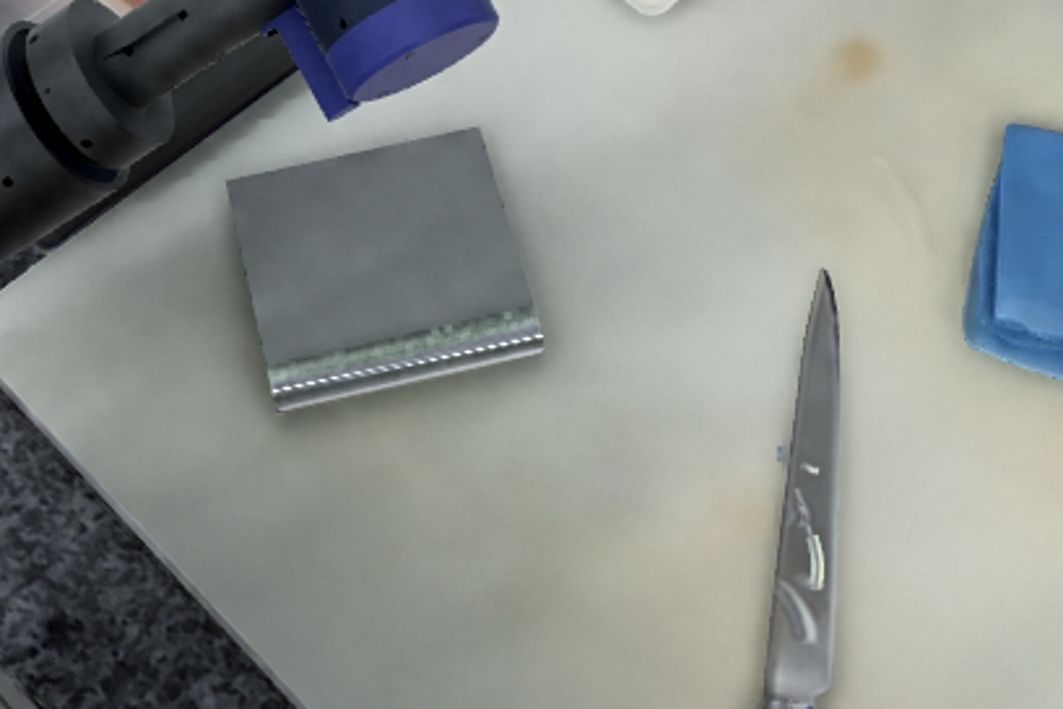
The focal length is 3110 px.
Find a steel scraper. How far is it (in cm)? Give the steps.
Position in the image: (427, 292)
Edge pixels: (252, 297), (512, 238)
Span in the image = √((512 - 252)² + (297 - 238)²) = 267 px
Physical span ≈ 11.5 cm
Depth = focal length × physical span / span in the image = 3110 × 11.5 / 267 = 134.0 cm
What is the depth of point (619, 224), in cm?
135.9
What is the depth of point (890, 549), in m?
1.259
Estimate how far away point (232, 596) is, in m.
1.280
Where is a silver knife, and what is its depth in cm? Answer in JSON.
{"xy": [814, 437], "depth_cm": 128.6}
